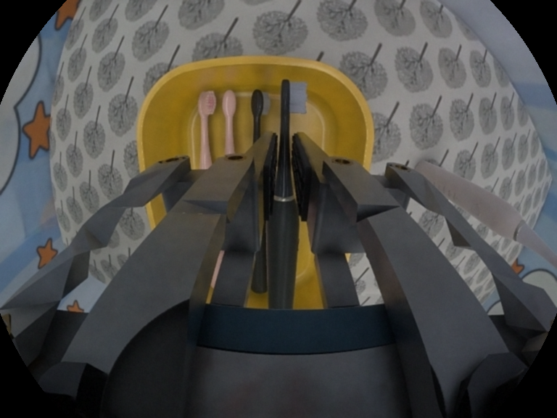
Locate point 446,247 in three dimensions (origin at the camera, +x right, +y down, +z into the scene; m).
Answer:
(0.249, 0.056, 0.229)

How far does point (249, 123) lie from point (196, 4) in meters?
0.15

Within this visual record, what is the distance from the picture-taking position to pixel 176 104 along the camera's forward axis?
0.14m

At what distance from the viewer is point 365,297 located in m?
0.27

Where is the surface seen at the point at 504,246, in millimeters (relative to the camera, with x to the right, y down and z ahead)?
(473, 78, 233)

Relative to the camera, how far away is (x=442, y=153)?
0.17 metres

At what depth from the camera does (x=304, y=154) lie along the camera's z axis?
77 millimetres

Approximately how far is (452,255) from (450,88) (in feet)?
0.79

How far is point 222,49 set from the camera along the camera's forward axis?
0.14 meters

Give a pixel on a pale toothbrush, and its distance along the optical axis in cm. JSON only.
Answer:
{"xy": [497, 217], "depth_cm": 7.8}

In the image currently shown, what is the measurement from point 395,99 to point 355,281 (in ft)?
0.74

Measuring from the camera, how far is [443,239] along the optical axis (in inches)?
8.79

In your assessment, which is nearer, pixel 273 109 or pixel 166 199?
pixel 166 199

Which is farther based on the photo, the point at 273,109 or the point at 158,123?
the point at 273,109

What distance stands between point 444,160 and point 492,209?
121mm

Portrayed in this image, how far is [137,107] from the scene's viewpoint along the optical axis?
16.3cm

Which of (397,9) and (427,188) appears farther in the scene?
(397,9)

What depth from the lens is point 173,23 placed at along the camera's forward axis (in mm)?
126
